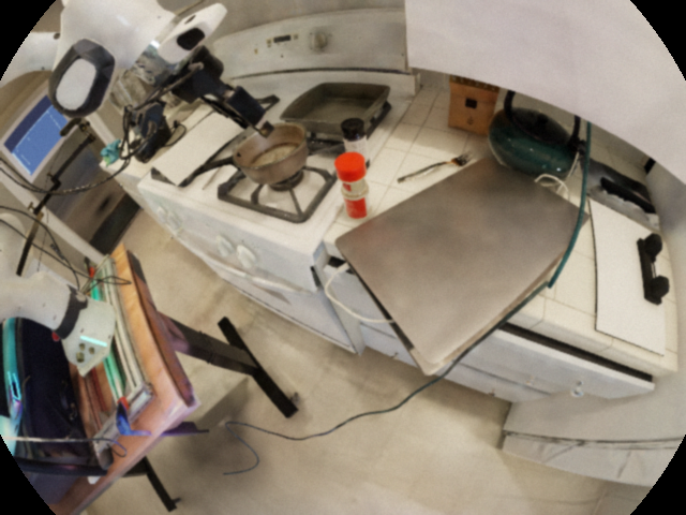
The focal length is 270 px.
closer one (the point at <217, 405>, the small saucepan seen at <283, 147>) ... The small saucepan seen at <283, 147>.
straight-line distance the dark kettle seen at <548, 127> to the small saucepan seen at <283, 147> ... 57.1 cm.
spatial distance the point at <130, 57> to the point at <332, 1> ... 68.4 cm.
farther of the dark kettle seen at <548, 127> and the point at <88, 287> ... The point at <88, 287>.
